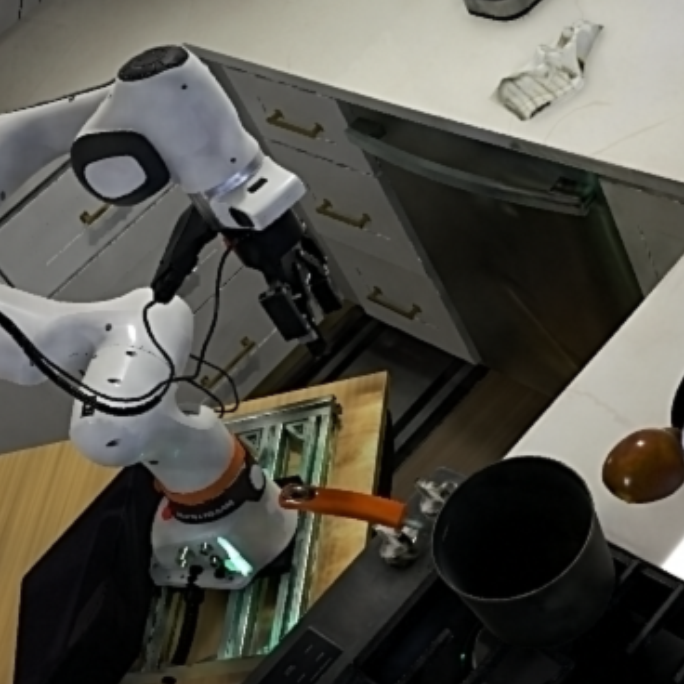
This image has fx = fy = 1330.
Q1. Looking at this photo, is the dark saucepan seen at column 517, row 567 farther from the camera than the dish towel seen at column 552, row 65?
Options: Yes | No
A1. No

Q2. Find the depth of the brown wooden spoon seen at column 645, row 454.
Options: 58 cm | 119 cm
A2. 119 cm

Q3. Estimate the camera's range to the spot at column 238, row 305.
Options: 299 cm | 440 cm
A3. 299 cm

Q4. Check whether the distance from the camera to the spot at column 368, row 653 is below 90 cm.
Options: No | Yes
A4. No

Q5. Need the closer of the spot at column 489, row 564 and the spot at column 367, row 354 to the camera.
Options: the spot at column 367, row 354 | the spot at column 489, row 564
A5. the spot at column 489, row 564

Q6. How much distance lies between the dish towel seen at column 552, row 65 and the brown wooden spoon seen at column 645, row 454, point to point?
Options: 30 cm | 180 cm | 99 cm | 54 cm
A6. 99 cm

